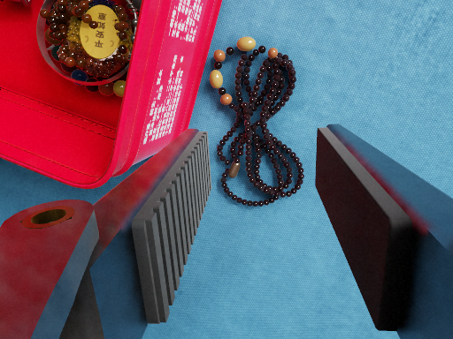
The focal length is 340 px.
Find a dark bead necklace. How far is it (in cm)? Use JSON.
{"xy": [279, 77], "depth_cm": 15.6}
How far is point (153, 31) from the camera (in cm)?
10.9
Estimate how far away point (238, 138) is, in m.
0.170
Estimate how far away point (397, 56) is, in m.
0.147
